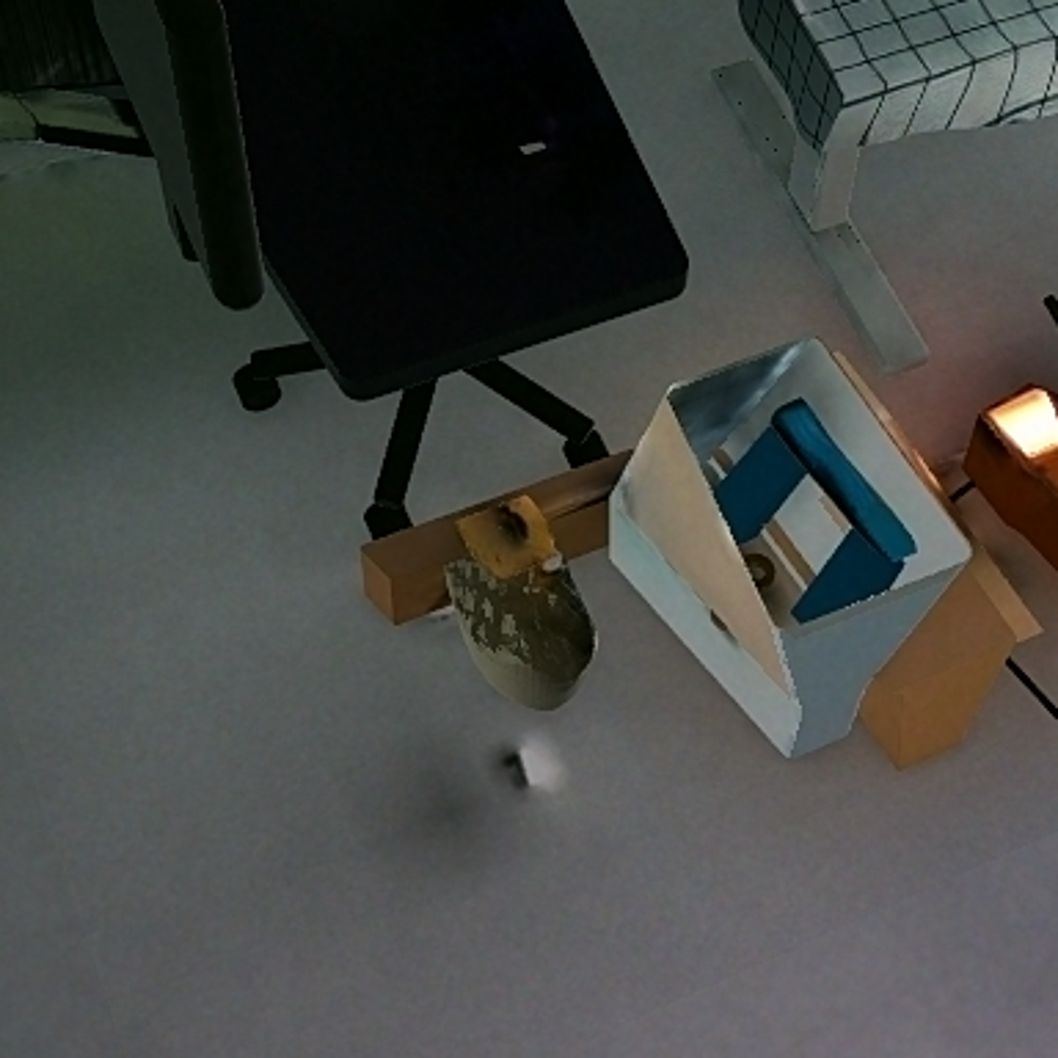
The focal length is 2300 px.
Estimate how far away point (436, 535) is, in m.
2.61
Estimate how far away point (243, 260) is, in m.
2.14
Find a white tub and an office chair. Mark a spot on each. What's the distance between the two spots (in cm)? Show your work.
White tub: at (665, 497), depth ≈ 253.7 cm
Office chair: at (527, 188), depth ≈ 244.4 cm
Gap across the image ≈ 36.0 cm
Depth gap = 253.7 - 244.4 = 9.3 cm
Distance = √(gap across the image² + depth gap²) = √(36.0² + 9.3²) = 37.2 cm
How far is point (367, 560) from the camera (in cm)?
259.7
